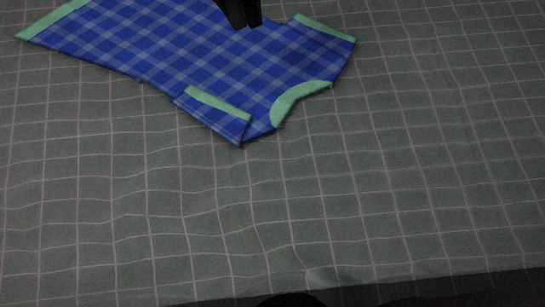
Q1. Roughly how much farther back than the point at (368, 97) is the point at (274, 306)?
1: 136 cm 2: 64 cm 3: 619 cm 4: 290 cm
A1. 2

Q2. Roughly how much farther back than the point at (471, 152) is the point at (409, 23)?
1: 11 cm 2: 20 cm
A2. 2

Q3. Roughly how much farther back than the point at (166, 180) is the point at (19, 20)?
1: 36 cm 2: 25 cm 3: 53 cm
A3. 2

